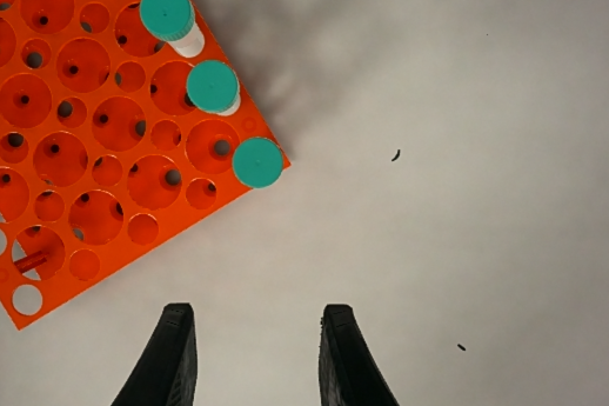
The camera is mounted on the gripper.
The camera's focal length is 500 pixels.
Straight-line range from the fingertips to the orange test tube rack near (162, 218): 6.0 inches.
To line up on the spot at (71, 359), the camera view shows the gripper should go down.
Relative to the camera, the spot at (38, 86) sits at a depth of 12.4 inches.
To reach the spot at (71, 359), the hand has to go left.
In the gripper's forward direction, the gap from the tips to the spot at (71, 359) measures 5.0 inches.
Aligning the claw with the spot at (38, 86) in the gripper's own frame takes 5.6 inches left and 0.9 inches down.
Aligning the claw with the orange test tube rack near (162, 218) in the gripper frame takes 2.1 inches left and 2.6 inches down.
